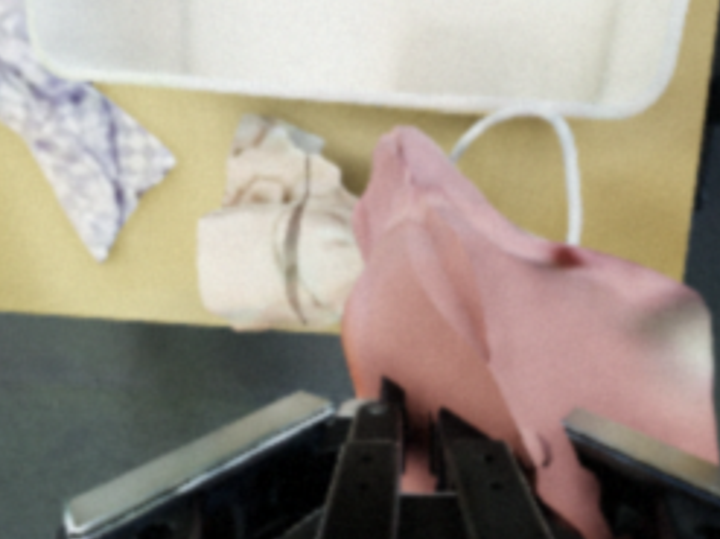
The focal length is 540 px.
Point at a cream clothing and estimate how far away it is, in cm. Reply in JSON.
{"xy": [257, 263], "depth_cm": 41.6}
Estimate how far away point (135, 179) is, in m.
0.52
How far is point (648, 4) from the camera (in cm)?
31.4
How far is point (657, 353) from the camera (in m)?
0.14
